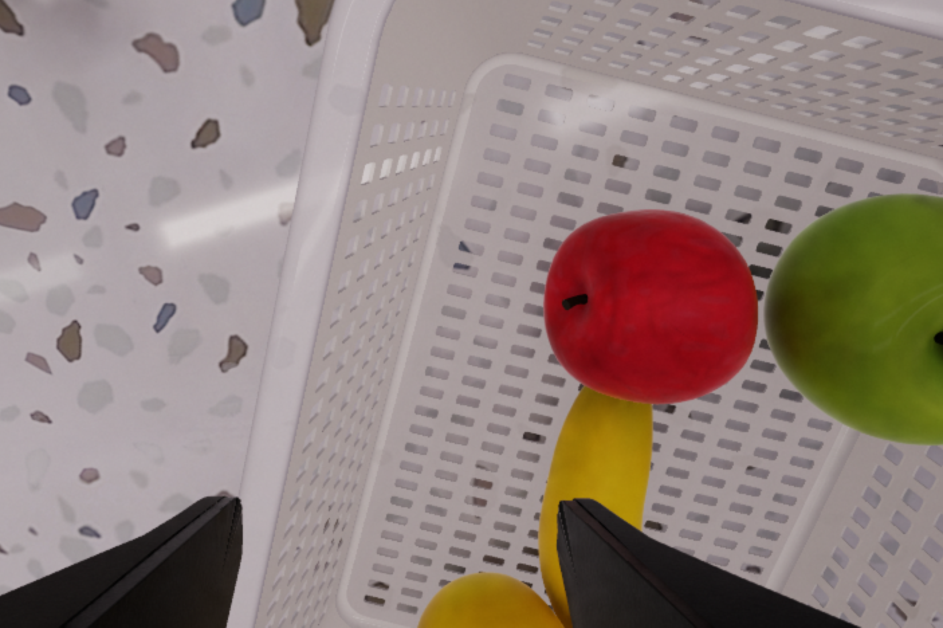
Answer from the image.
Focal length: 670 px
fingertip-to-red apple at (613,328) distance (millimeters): 106
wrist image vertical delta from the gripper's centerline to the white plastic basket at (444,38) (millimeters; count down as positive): -132
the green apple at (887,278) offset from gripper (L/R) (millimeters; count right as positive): 139
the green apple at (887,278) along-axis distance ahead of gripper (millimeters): 59
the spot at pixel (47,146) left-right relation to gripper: left
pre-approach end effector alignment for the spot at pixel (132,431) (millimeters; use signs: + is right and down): -131, -1
